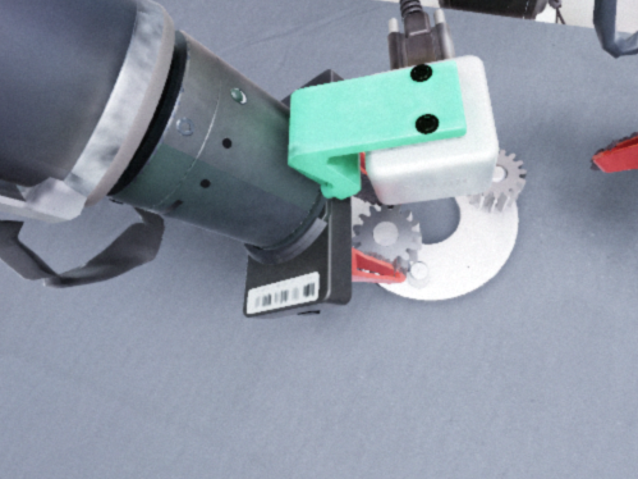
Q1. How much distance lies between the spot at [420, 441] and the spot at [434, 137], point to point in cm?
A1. 21.3 cm

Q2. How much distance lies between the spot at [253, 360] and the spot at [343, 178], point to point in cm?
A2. 20.1 cm

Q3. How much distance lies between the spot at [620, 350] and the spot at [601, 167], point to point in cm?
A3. 12.6 cm

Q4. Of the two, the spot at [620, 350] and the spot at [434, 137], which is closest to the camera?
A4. the spot at [434, 137]

